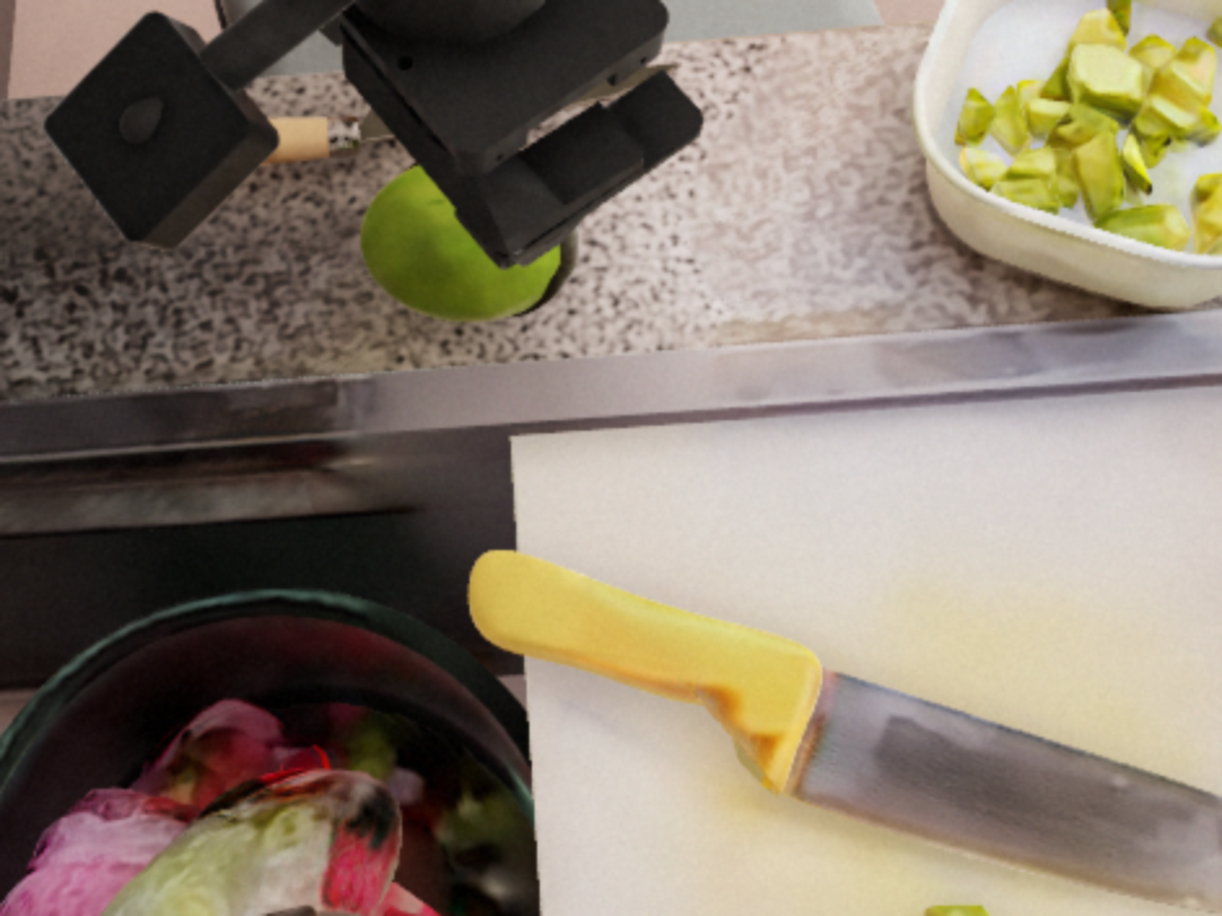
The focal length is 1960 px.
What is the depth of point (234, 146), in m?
0.456
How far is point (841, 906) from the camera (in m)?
0.601
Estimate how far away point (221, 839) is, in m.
0.658
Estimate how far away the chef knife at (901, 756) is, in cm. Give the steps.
Physical size ≈ 4.3 cm
Edge pixels: (876, 827), (923, 698)
Size in pixels = √((923 − 876)² + (827 − 698)²) = 137 px
Depth = focal length × physical size ÷ size in pixels = 1960 × 4.3 ÷ 137 = 61.5 cm
